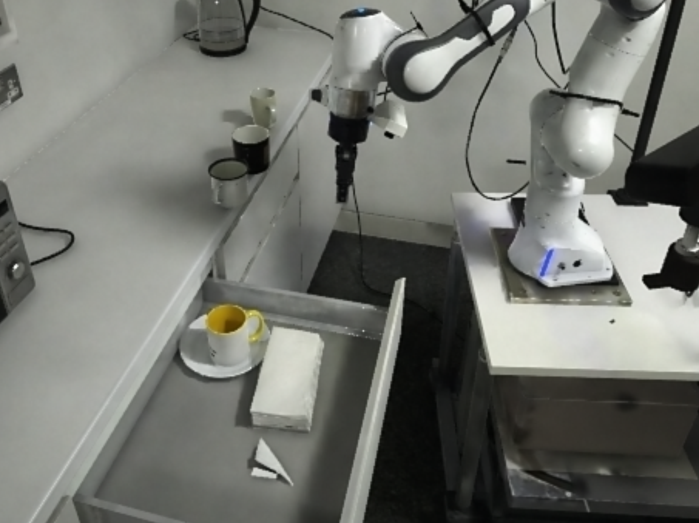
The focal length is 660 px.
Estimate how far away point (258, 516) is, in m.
1.074
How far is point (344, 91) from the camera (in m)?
1.136
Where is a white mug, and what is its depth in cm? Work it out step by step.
Position in the image: (232, 318)
Edges: (234, 305), (234, 365)
Size in the image = 365 - 305 = 60 px
Physical size ~ 11.7 cm
Depth = focal length * physical size / size in the image = 660 * 11.7 / 60 = 128.7 cm
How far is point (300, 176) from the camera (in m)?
2.058
